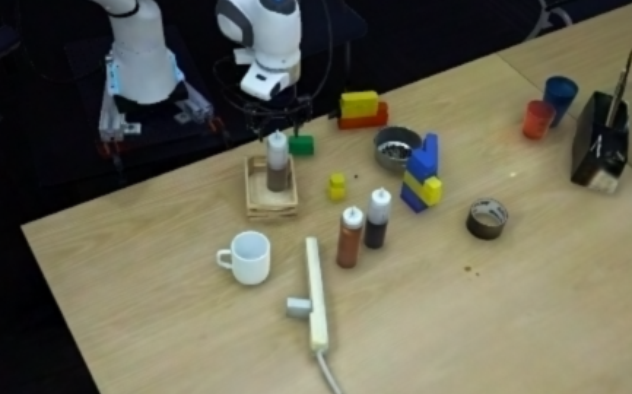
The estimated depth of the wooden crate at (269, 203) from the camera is 1.7 m.
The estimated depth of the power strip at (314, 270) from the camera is 1.5 m.
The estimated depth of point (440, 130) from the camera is 1.9 m.
